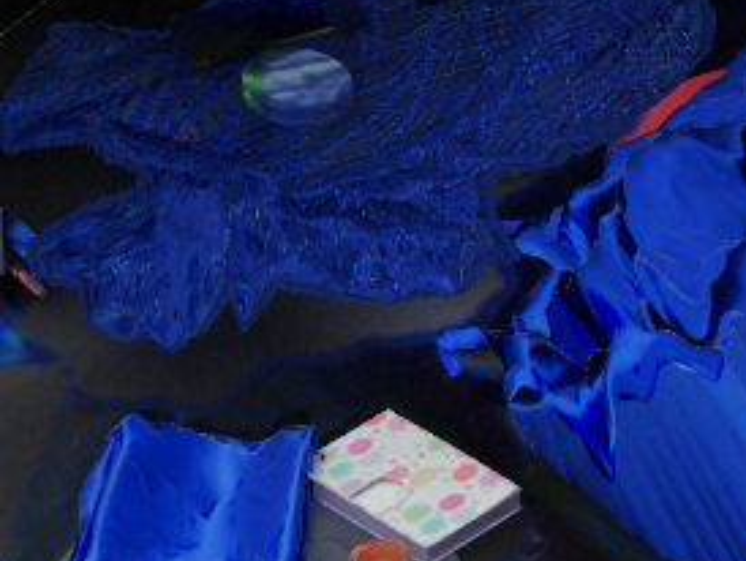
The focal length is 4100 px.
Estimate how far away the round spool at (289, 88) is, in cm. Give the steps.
Real size ≈ 9.7 cm
Opposite edges: (242, 88), (351, 88)
Size in the image = 351 - 242 = 109 px
Distance from the camera = focal length · real size / size in the image = 4100 · 9.7 / 109 = 364.9 cm
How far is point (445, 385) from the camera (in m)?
3.384
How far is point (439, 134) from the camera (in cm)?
363.5
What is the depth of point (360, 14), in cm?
378.1
